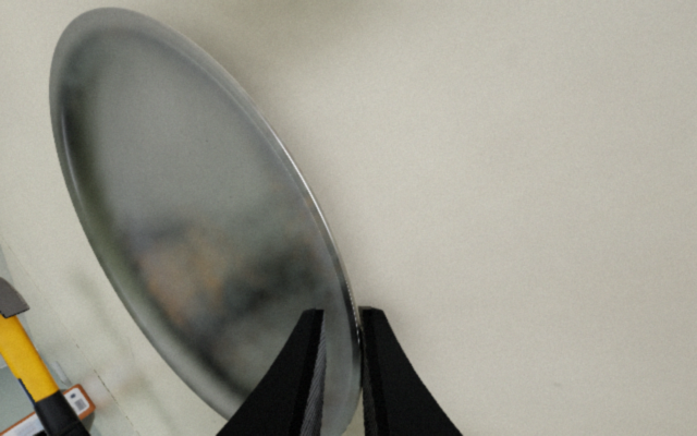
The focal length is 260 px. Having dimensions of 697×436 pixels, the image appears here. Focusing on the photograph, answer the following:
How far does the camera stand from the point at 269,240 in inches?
3.98

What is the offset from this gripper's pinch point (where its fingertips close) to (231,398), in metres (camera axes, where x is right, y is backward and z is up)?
(-0.069, -0.070, -0.070)

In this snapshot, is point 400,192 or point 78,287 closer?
point 400,192

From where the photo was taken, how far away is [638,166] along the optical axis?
0.046m

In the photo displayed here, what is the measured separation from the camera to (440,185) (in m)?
0.064

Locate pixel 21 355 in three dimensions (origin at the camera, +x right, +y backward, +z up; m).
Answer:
(-0.233, -0.189, -0.098)

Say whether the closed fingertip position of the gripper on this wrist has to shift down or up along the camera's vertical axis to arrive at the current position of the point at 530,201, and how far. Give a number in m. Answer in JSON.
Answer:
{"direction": "up", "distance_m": 0.042}

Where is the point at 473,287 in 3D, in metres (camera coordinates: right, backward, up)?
(0.032, -0.069, -0.018)

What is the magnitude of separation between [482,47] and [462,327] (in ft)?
0.223

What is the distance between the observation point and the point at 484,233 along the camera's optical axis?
0.206ft

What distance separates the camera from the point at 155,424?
380 mm

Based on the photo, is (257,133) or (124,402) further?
(124,402)

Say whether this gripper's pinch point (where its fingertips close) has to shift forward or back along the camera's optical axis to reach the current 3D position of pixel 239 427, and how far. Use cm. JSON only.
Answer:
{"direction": "back", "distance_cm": 4.1}

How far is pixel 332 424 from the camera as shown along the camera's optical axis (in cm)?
10.0

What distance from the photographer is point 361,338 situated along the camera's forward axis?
2.89 inches

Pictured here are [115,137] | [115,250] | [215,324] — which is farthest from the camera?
[115,250]

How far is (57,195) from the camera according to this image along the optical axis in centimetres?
22.9

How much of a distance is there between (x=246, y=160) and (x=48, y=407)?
259 mm

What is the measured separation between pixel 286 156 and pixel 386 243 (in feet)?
0.121

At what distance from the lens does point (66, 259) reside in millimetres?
297

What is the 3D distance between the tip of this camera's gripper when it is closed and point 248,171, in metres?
0.064

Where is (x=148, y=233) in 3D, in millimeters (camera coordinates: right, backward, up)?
(-118, -156, -9)

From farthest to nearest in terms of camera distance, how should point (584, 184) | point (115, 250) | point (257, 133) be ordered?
point (115, 250) → point (257, 133) → point (584, 184)

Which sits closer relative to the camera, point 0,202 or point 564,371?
point 564,371

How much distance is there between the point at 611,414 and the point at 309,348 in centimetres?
7.3

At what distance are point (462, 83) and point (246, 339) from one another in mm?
147

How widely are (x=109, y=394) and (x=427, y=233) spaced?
0.728 m
